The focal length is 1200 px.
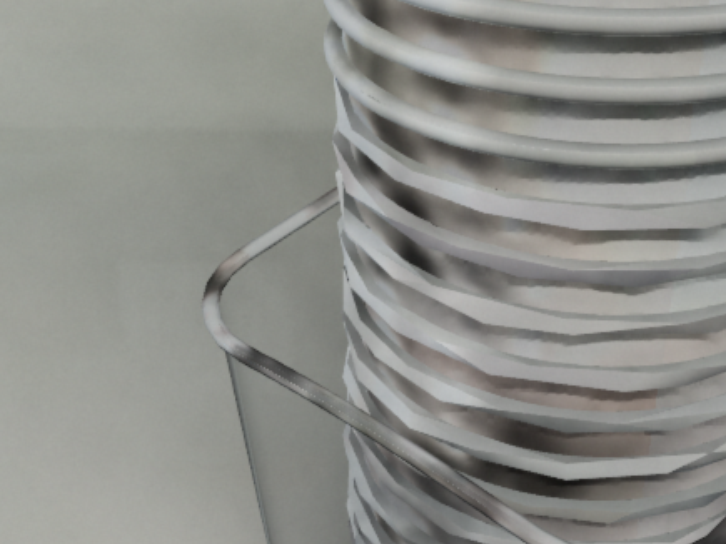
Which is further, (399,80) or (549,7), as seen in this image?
(399,80)

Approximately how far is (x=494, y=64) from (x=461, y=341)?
0.048m

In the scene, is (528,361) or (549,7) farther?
(528,361)

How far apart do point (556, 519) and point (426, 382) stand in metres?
0.033

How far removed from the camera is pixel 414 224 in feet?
0.600

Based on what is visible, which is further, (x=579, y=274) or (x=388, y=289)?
(x=388, y=289)

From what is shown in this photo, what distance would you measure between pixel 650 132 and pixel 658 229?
16 mm

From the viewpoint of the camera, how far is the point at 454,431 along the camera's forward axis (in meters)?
0.200

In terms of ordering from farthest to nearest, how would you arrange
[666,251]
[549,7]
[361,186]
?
[361,186] > [666,251] > [549,7]

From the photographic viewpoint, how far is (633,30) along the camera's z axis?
150 mm

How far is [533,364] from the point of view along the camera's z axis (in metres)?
0.184

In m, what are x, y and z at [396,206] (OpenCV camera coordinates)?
(0.005, -0.010, 0.187)

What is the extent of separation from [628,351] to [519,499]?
0.114 ft

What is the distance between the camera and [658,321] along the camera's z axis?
0.177 meters

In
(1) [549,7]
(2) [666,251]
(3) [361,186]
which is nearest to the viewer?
(1) [549,7]

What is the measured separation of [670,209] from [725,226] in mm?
11

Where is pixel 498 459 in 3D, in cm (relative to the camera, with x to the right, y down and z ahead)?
(2.2, 3.1, 19.7)

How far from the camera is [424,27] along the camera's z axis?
166 millimetres

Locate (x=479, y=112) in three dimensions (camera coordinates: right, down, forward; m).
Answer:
(0.016, -0.022, 0.167)

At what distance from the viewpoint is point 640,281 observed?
0.565ft

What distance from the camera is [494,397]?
0.631 feet

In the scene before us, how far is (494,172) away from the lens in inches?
6.74
